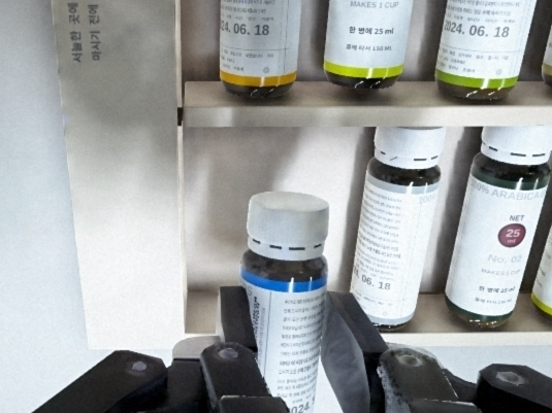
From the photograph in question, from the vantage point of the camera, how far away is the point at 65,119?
17.8 cm

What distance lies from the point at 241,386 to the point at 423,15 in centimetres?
14.4

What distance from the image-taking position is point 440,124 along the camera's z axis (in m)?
0.197

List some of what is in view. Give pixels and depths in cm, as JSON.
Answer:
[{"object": "white-labeled bottle", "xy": [411, 204], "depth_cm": 20.7}]

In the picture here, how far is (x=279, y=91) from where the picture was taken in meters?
0.186

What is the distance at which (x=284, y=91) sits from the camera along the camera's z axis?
0.188 m

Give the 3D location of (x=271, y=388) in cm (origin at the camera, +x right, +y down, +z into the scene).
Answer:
(-0.2, 5.0, 16.6)

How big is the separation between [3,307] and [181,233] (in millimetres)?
93

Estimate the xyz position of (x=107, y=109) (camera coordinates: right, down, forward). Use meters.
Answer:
(-0.051, -0.029, 0.179)

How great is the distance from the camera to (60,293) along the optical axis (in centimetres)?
23.6

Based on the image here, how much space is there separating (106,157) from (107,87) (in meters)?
0.022

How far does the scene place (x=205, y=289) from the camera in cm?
24.1

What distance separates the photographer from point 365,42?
18.2 centimetres

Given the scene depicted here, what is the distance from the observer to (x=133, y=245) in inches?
7.87

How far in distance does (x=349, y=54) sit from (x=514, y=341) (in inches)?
5.06

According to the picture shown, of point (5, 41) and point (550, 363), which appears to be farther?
point (550, 363)

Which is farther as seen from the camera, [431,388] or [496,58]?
[496,58]

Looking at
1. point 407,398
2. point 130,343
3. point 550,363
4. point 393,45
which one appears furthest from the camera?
point 550,363
